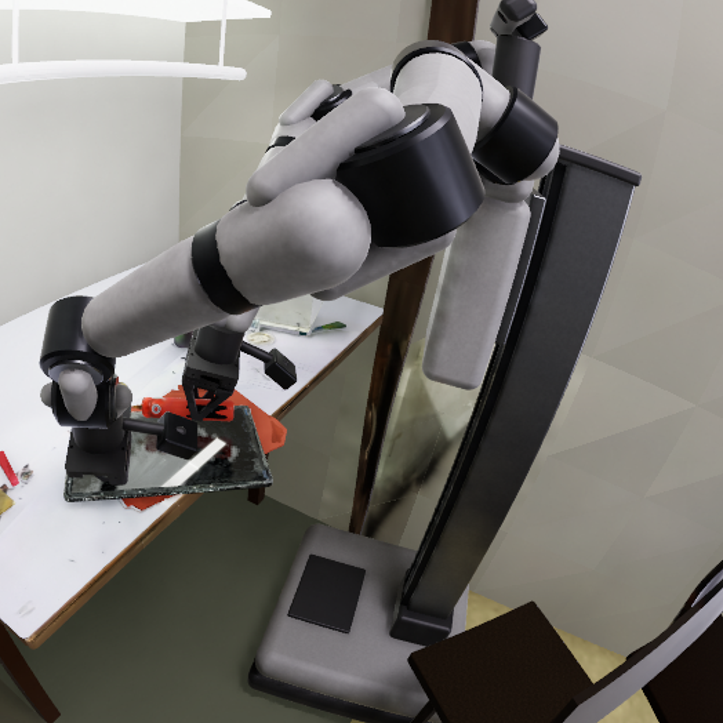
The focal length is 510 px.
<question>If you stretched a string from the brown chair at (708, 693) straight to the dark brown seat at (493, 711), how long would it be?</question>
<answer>~60.3 cm</answer>
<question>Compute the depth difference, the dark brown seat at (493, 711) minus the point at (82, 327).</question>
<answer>~33.4 cm</answer>
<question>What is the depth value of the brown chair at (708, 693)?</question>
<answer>~80.0 cm</answer>
